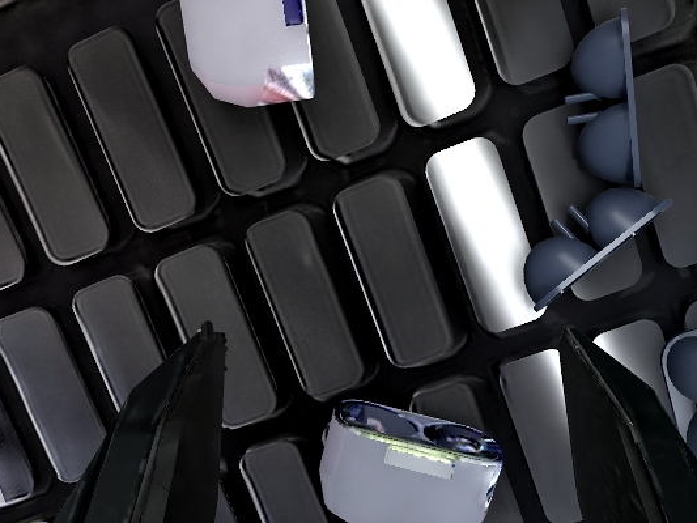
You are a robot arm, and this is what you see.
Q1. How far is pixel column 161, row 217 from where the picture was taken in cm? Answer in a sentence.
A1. I'd estimate 18.2 cm.

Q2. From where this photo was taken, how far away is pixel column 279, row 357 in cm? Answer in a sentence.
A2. Pixel column 279, row 357 sits about 19.1 cm away.

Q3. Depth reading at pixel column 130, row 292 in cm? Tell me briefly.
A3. Close to 18.7 cm.

